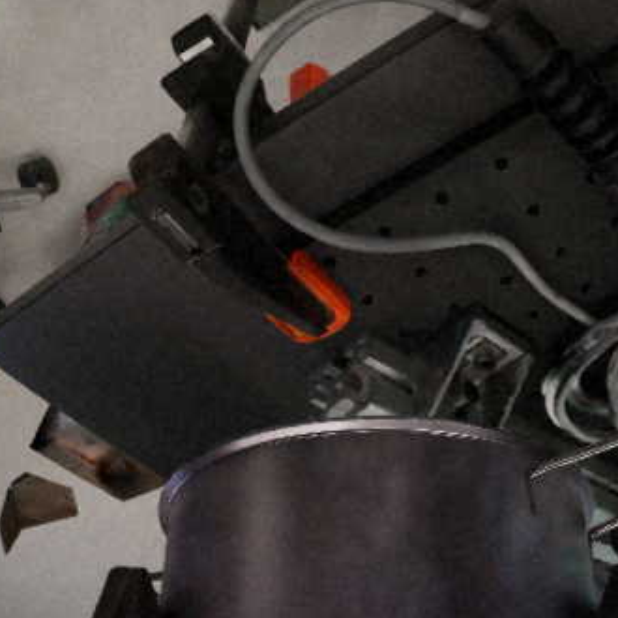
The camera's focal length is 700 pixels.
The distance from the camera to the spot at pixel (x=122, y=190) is 1064 mm.
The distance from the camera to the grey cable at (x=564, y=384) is 282 mm.
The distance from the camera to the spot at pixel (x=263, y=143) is 244 mm.
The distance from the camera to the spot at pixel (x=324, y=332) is 274 mm.
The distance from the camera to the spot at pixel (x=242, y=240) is 249 mm.
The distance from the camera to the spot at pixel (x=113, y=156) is 1061 mm.
